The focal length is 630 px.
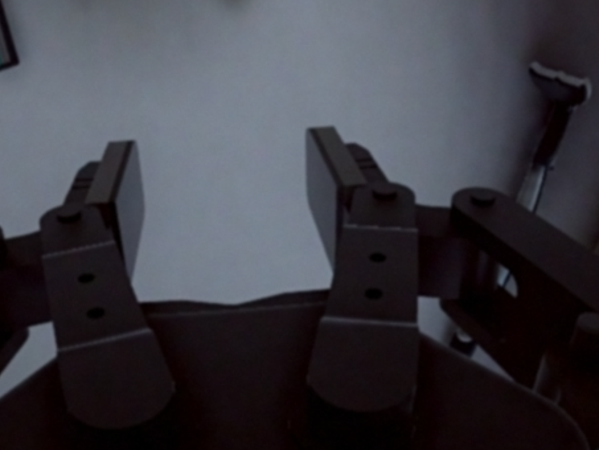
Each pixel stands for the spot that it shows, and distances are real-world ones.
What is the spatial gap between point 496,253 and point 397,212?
2.0cm

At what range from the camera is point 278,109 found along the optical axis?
0.708ft

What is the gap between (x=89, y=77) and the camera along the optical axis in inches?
8.09

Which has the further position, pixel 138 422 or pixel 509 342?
pixel 509 342

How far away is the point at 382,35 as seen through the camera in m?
0.212

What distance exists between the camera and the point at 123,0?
19.9 cm

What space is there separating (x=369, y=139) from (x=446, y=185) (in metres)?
0.035

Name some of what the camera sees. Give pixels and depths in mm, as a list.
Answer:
- razor handle [546, 150]: 221 mm

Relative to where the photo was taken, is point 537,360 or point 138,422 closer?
point 138,422

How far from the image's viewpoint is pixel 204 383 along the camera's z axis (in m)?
0.078

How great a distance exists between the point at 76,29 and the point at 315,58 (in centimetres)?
8.5

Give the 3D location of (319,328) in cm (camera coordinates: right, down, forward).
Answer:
(0.2, 1.2, 7.4)

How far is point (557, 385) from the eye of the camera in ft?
0.278

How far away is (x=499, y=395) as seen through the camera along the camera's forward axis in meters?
0.075

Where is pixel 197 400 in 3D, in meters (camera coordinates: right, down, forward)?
(-0.012, 0.022, 0.075)

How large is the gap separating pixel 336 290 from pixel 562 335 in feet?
0.127

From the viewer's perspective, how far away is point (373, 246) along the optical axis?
9.5cm
